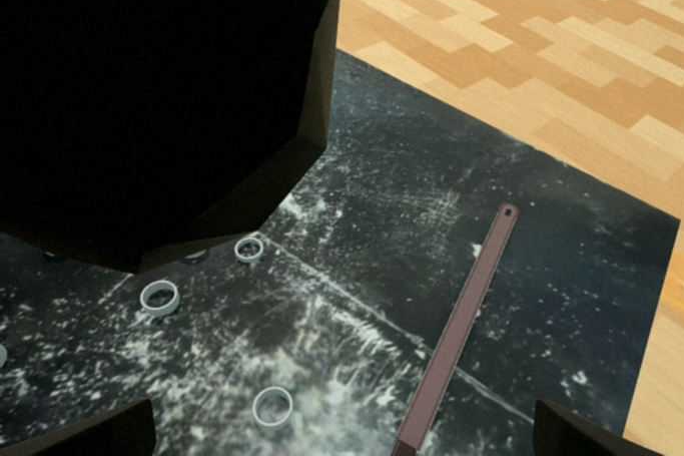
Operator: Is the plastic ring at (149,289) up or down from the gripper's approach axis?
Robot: Down.
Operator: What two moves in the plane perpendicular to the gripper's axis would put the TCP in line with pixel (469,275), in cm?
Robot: 6.9 centimeters to the right; 3.5 centimeters down.
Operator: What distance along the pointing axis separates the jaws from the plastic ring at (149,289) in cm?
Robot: Roughly 15.6 centimeters.
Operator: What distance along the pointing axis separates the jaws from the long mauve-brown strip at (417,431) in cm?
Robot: Roughly 10.7 centimeters.
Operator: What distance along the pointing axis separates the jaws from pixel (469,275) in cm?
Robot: Roughly 19.5 centimeters.
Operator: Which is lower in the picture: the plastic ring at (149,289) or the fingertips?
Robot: The fingertips.
